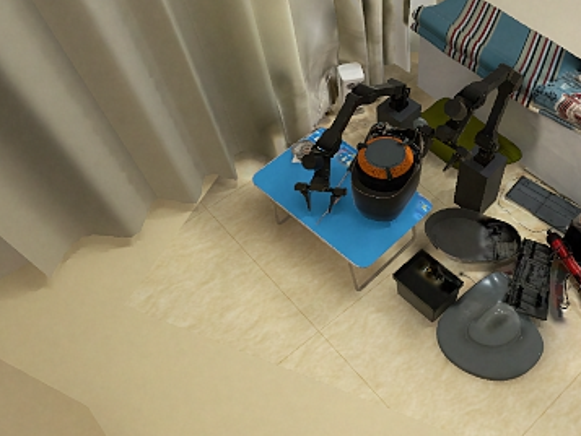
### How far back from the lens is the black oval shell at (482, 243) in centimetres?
213

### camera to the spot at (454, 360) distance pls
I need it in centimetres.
183

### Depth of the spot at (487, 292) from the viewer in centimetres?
195

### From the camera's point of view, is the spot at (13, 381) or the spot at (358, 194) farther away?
spot at (358, 194)

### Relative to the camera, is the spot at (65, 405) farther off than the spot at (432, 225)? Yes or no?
No.

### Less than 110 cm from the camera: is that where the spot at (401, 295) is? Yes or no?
No.

